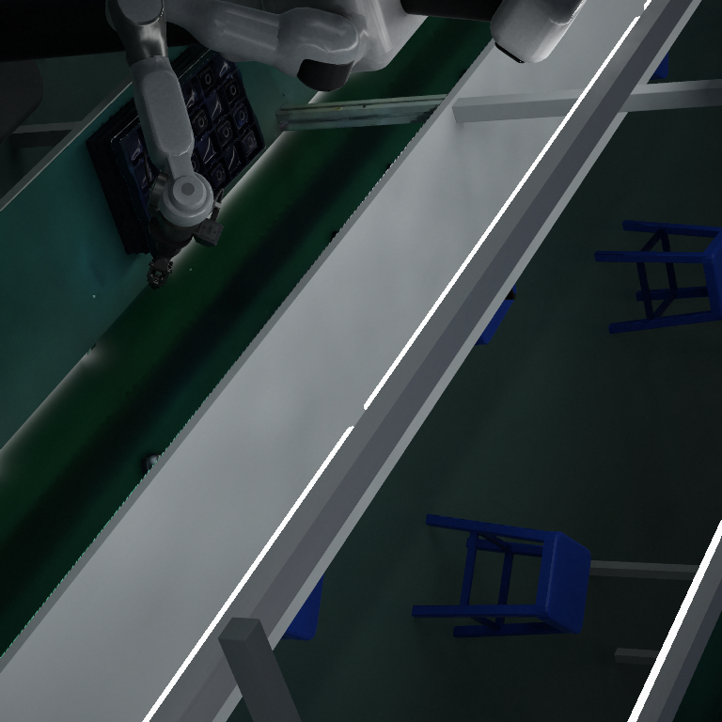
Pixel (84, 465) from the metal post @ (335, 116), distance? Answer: 3.3 feet.
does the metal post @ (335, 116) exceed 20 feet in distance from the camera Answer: No.
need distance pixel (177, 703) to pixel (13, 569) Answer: 4.7 feet.
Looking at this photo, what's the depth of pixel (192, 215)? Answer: 11.9 feet.
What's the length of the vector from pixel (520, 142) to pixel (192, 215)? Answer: 4.3 feet.
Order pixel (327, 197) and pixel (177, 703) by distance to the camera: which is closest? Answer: Pixel (177, 703).
